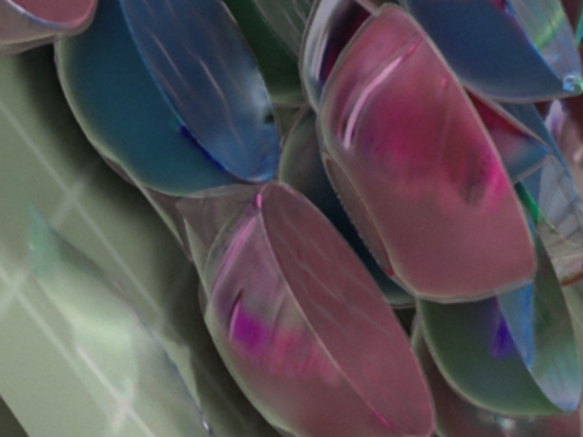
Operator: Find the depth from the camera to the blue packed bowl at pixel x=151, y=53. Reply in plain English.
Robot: From where the picture was taken, the blue packed bowl at pixel x=151, y=53 is about 16.3 inches away.
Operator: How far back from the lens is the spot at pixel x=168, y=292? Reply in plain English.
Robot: In camera coordinates, the spot at pixel x=168, y=292 has a depth of 17.3 inches.
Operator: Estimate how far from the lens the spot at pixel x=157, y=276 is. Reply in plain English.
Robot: The camera sees the spot at pixel x=157, y=276 at a depth of 17.3 inches.
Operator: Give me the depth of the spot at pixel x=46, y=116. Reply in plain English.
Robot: The spot at pixel x=46, y=116 lies at roughly 16.8 inches from the camera.
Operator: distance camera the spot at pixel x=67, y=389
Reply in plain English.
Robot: The distance from the camera to the spot at pixel x=67, y=389 is 14.7 inches.
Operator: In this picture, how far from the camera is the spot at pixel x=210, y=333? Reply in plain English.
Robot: The estimated depth of the spot at pixel x=210, y=333 from the camera is 17.7 inches.
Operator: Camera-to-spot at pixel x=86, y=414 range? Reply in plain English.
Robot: Seen from the camera, the spot at pixel x=86, y=414 lies at a depth of 14.8 inches.
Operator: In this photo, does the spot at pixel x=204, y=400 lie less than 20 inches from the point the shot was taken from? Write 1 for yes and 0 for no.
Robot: 1
